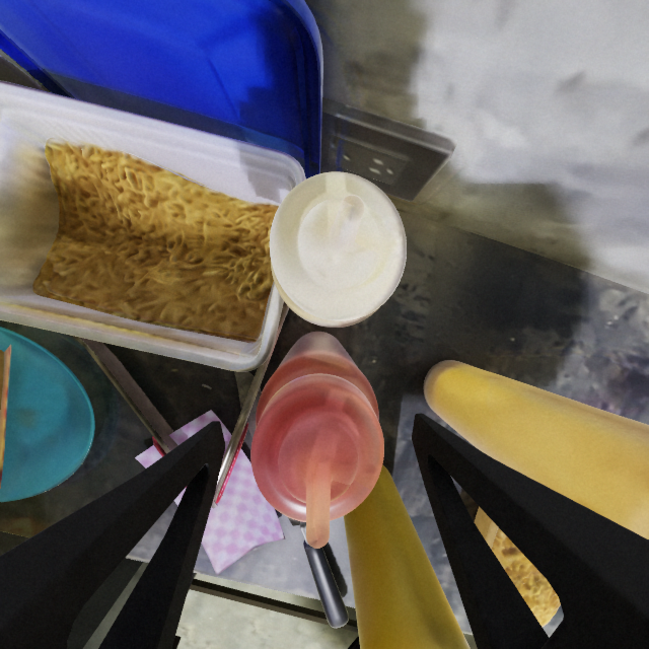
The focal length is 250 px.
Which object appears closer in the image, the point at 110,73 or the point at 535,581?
the point at 110,73

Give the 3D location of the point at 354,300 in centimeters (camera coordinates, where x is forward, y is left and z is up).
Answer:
(9.6, -1.1, 0.9)

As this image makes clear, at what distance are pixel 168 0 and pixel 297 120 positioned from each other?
0.272ft

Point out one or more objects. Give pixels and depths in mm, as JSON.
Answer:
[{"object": "knife", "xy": [325, 581], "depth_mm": 291}, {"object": "white plastic tub", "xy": [27, 127], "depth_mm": 214}]

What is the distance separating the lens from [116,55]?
18.1cm

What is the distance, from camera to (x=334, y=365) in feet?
0.406

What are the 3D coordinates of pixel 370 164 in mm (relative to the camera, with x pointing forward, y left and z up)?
(215, -39, 135)

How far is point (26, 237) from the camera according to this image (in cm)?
23.3

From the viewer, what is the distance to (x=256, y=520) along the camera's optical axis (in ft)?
0.987

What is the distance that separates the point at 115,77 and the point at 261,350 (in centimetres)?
24.9

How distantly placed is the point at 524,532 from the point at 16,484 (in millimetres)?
467

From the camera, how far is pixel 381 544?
194 millimetres

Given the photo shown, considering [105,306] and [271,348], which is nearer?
[271,348]

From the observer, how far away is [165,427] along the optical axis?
296mm

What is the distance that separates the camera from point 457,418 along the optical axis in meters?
0.231

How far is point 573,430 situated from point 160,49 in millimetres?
338

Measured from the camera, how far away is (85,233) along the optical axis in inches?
10.25

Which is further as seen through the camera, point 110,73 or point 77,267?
point 77,267
